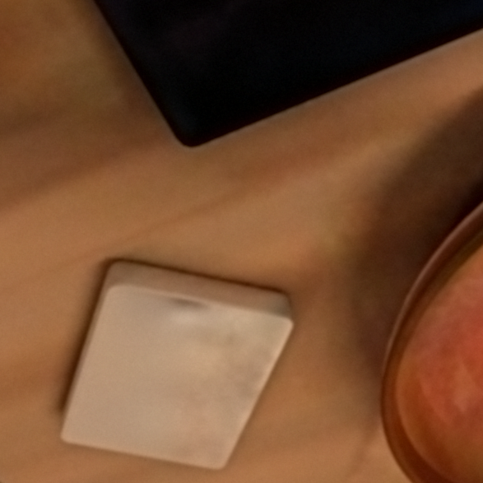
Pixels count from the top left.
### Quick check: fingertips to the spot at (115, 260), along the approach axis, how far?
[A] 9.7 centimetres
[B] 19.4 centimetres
A

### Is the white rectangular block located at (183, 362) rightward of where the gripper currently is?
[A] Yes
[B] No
B

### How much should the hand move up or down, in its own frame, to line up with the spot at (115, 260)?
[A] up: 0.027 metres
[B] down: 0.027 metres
B

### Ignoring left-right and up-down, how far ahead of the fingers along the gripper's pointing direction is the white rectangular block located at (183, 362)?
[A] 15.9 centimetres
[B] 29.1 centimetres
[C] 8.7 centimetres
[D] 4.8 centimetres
C

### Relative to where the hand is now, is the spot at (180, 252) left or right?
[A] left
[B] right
A

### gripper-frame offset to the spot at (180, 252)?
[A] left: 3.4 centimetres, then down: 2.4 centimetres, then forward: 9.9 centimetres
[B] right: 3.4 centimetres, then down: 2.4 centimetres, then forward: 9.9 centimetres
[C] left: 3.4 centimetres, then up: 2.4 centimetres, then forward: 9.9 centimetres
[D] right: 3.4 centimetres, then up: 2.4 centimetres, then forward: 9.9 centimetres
A

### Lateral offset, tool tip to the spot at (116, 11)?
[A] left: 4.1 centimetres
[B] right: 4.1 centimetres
A

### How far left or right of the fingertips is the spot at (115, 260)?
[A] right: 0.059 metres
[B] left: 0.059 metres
B

